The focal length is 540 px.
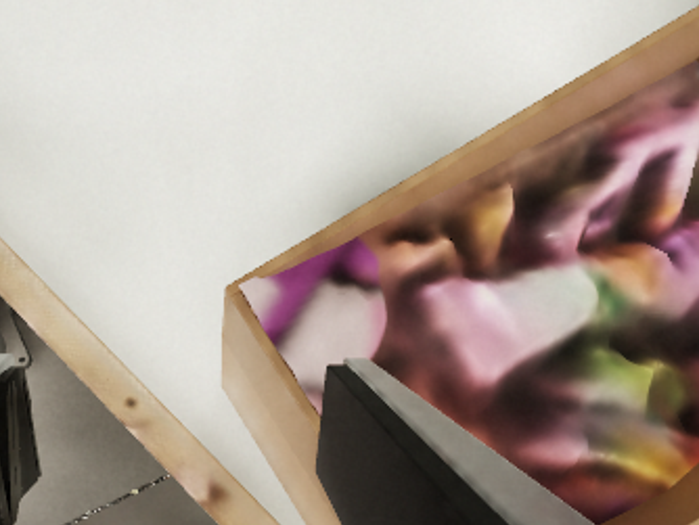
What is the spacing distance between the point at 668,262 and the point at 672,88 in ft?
0.236

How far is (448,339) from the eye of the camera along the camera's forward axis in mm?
158

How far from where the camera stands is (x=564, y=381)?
17.5cm

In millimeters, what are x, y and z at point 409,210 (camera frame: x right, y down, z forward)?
(12, -11, 175)

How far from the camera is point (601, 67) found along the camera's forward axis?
0.574 ft

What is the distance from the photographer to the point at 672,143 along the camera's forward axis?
0.741 feet

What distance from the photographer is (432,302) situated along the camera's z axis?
0.160 meters

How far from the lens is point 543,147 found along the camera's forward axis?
0.212m

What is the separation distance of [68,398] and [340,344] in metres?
0.480

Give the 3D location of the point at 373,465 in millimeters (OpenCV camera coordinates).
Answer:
(2, 24, 63)

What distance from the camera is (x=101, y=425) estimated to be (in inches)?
19.47

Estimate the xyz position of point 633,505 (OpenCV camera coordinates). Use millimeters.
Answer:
(69, 67, 157)

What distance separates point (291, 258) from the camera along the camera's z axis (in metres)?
0.139

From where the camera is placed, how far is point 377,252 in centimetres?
16.1
